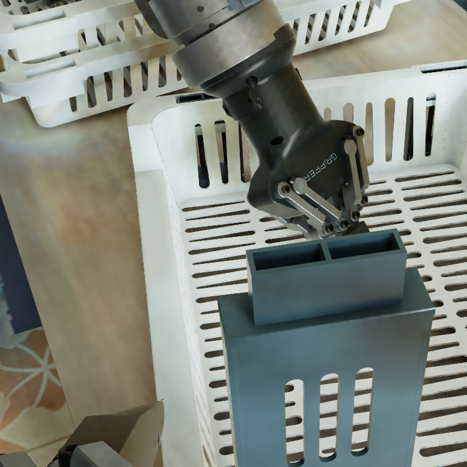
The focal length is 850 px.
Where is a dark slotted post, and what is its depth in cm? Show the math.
Location: (301, 321)
Endpoints: (226, 384), (426, 362)
Size in pixels = sqrt((426 - 226)^2 + (384 - 362)^2) = 201 px
Physical size: about 5.5 cm
Depth = focal length * physical size / size in pixels = 850 * 5.5 / 201 = 23.3 cm
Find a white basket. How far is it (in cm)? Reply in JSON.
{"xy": [460, 104], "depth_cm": 67.8}
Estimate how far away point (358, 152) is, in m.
0.570
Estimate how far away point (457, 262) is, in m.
0.633
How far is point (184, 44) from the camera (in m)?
0.533
